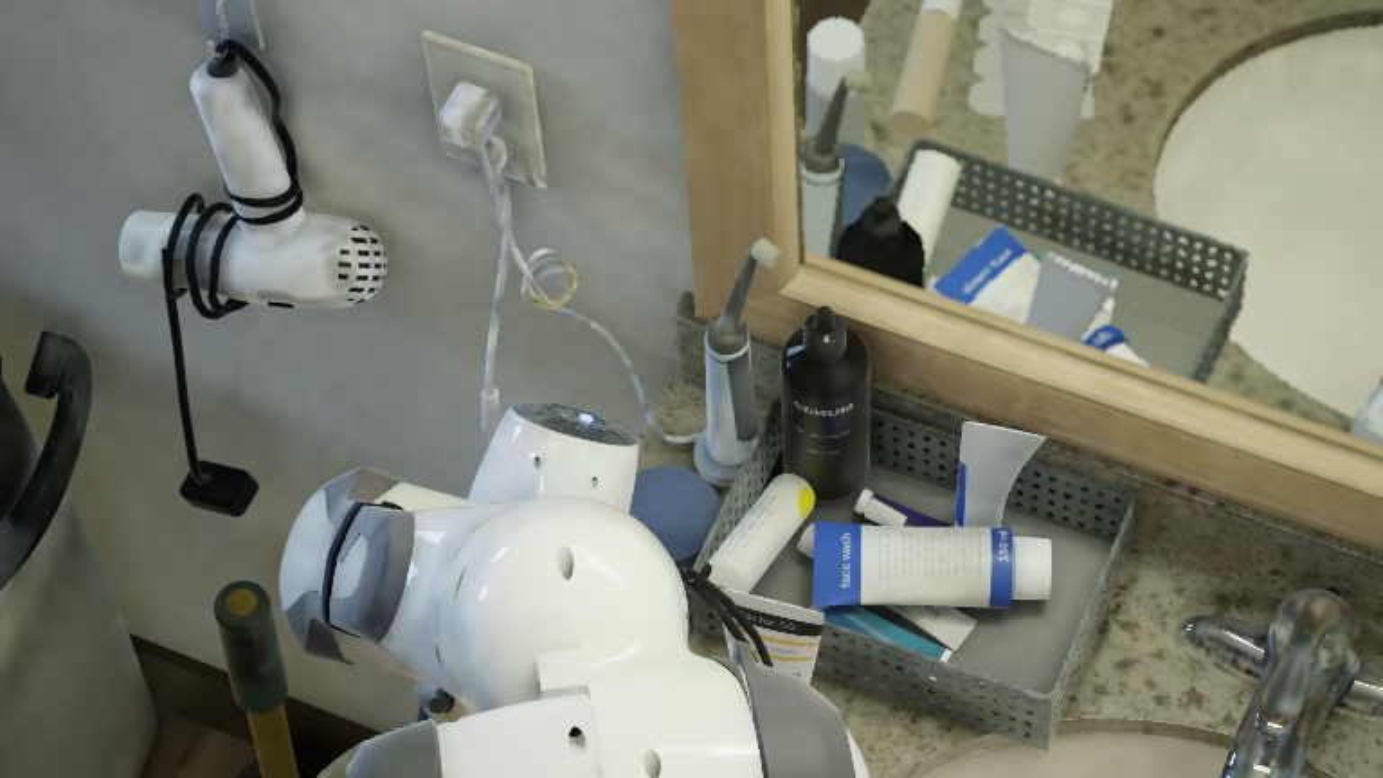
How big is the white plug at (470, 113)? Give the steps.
True span: about 3.7 cm
Endpoints: (453, 142), (486, 89)
Span in the image = sqrt((486 - 453)^2 + (142 - 89)^2) = 62 px
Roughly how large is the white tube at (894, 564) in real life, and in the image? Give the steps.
True span: about 12.0 cm
Endpoints: (814, 564), (1013, 566)
Span in the image = sqrt((1013 - 814)^2 + (566 - 564)^2) = 199 px
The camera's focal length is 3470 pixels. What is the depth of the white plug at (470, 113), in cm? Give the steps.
Distance from the camera = focal length * true span / span in the image = 3470 * 3.7 / 62 = 207.1 cm
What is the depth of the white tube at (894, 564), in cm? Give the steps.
Distance from the camera = focal length * true span / span in the image = 3470 * 12.0 / 199 = 209.2 cm
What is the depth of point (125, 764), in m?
2.96
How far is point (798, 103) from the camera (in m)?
1.93
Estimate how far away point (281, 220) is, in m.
2.21
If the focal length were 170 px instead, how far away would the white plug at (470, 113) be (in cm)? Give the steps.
Distance from the camera = focal length * true span / span in the image = 170 * 3.7 / 62 = 10.1 cm
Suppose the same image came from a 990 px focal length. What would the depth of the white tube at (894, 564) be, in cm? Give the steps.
Distance from the camera = focal length * true span / span in the image = 990 * 12.0 / 199 = 59.7 cm
